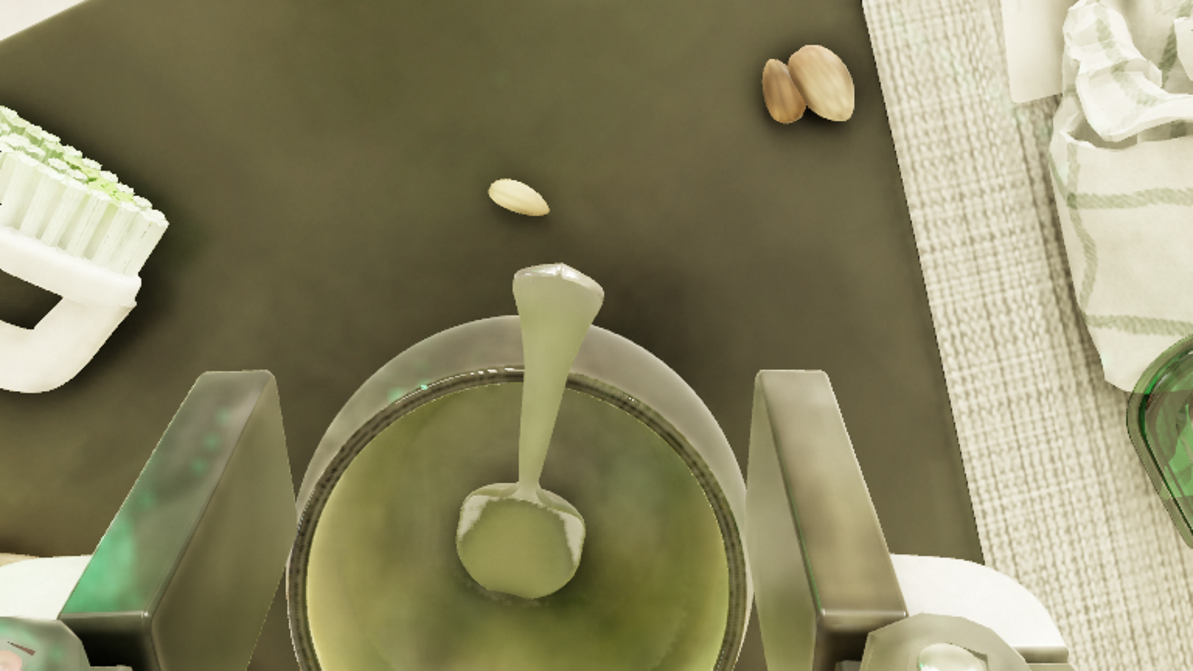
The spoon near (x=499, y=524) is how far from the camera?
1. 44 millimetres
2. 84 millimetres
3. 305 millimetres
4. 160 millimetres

3. 305 millimetres

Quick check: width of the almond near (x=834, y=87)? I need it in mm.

14 millimetres

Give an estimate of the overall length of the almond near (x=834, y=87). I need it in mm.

24 millimetres

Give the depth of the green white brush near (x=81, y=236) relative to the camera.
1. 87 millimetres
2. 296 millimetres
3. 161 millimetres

2. 296 millimetres

